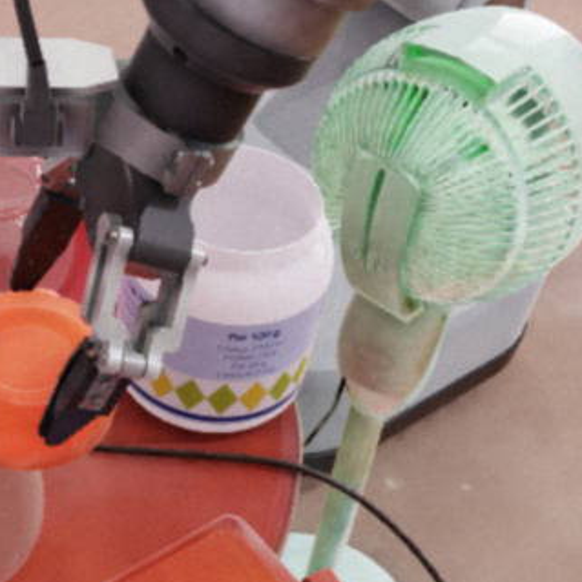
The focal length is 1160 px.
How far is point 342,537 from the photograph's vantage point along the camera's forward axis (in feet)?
4.314

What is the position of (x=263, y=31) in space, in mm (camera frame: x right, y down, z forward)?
(-10, -86, 396)

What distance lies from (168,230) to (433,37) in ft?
1.931

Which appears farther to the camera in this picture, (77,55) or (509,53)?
(509,53)

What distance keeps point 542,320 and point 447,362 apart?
15.77 inches

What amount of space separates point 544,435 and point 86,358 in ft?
4.716

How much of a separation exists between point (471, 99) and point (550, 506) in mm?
915

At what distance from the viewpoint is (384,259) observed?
1002 mm

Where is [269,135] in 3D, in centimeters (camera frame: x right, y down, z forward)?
(-3.1, -20.7, 157.8)

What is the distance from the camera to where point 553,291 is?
6.669ft

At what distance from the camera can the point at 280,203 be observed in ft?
2.686

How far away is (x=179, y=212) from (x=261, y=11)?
0.082m

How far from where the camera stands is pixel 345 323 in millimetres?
1126

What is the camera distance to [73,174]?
497mm

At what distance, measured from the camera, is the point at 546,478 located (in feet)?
5.684

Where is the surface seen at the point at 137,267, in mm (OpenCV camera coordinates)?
(-58, -9, 435)

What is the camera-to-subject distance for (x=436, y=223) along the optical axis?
3.128 feet

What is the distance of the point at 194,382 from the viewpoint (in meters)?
0.761

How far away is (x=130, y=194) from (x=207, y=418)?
370mm
